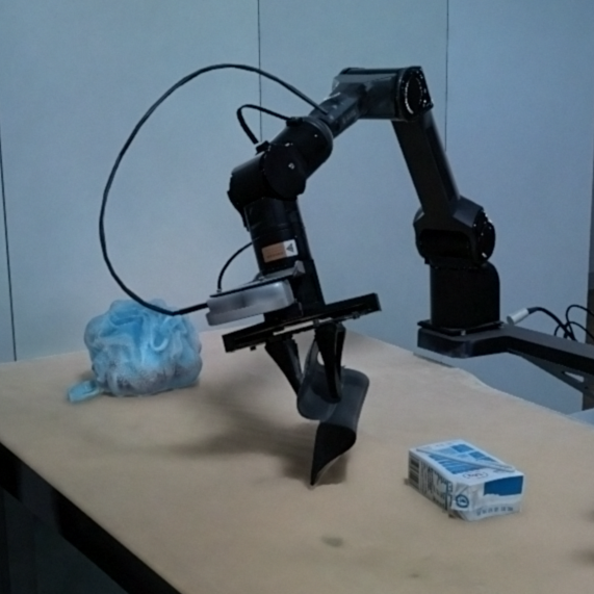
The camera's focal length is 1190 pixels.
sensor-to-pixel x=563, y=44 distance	2.2 m
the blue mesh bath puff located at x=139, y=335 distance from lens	1.5 m
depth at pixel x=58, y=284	1.7 m
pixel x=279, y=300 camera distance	1.1 m
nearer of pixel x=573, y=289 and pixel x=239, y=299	Pixel x=239, y=299
